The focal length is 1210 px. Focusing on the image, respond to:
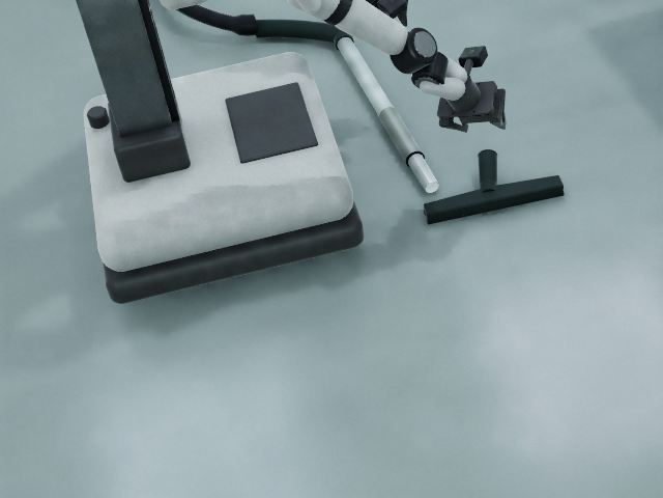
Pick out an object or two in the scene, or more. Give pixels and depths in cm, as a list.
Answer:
- silver metal vacuum wand (370, 84): 264.0 cm
- black vacuum hose (241, 24): 283.4 cm
- black floor nozzle (474, 200): 235.4 cm

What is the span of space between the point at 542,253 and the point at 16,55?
143.1 cm

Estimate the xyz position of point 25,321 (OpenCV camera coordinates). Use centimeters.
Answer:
(-58.7, 13.8, 232.3)

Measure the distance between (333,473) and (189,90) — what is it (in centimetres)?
86.6

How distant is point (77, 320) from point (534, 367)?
865 millimetres

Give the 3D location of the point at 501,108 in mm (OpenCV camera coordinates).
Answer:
(300, -247, 2132)

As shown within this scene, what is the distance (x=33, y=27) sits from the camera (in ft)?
9.950

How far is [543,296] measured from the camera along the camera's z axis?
7.235ft

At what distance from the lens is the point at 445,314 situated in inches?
86.73

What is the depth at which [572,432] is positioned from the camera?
1.992 metres

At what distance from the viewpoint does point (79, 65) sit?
2892mm

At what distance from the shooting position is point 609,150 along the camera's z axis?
245.4cm

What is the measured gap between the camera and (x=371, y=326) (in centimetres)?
220.6

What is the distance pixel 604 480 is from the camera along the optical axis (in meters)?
1.920

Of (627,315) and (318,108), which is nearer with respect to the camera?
(627,315)

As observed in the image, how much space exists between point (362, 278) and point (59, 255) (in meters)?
0.624

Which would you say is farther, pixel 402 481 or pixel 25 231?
pixel 25 231

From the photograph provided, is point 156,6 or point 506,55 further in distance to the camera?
point 156,6
